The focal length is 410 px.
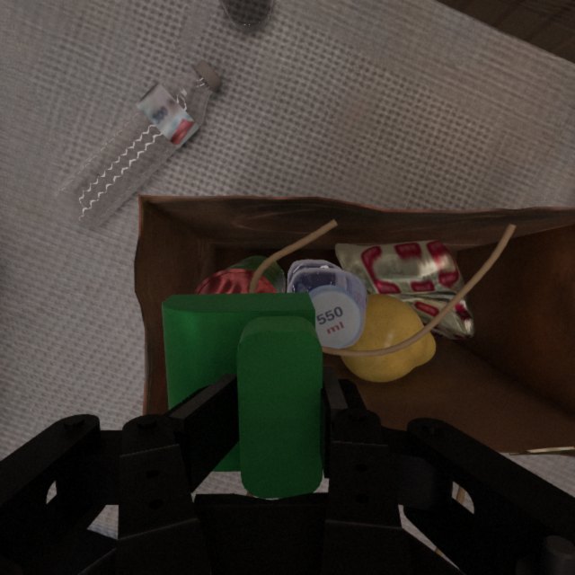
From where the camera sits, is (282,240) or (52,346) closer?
(282,240)

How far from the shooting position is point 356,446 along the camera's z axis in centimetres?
8.9

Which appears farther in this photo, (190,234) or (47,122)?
(47,122)

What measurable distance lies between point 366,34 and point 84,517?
19.45 inches

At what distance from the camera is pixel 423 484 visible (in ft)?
0.336

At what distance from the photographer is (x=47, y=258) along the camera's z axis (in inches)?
18.64

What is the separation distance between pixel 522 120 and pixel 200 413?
49.7 cm

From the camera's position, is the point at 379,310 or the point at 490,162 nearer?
the point at 379,310

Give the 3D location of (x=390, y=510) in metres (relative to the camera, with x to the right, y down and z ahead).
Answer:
(0.017, 0.037, 0.069)

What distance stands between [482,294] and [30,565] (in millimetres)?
412

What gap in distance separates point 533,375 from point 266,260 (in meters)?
0.249

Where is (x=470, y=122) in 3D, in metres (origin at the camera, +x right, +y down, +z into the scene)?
(0.203, -0.183, 0.459)

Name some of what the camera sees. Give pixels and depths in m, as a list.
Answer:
- clear empty bottle [172, 118]: 0.405 m

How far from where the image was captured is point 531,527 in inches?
2.96

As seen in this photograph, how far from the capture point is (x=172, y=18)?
1.445 ft

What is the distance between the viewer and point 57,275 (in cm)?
47.6

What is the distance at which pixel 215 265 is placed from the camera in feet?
1.527

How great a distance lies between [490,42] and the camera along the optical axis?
44.8 cm
